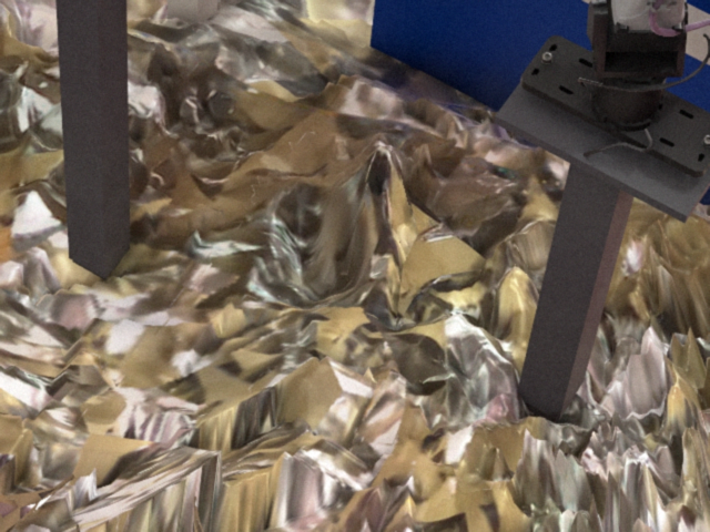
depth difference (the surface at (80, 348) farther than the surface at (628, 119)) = 0.71 m
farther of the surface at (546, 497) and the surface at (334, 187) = the surface at (334, 187)
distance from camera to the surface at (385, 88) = 3.29 m
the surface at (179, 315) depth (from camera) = 3.08 m
